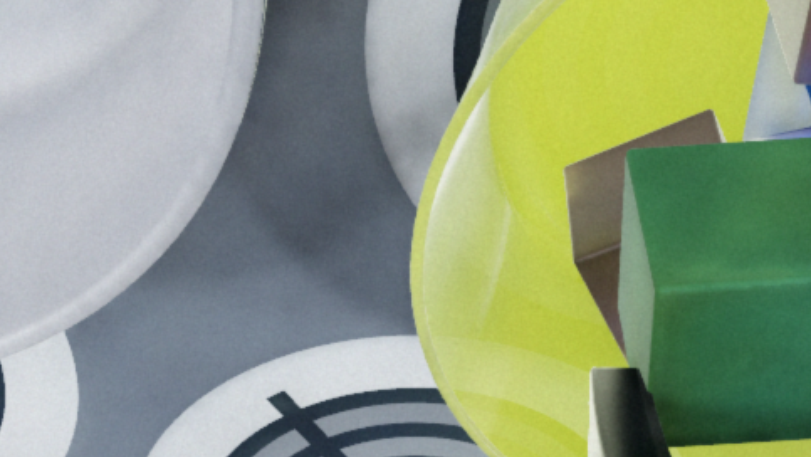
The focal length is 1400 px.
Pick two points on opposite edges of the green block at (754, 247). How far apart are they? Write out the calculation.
True size ≈ 3.5 cm
Opposite edges: (748, 141), (766, 441)
Size in pixels = √((766 - 748)² + (441 - 141)²) = 301 px
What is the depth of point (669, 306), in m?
0.15
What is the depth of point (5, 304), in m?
0.18
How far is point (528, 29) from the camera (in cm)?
15.6
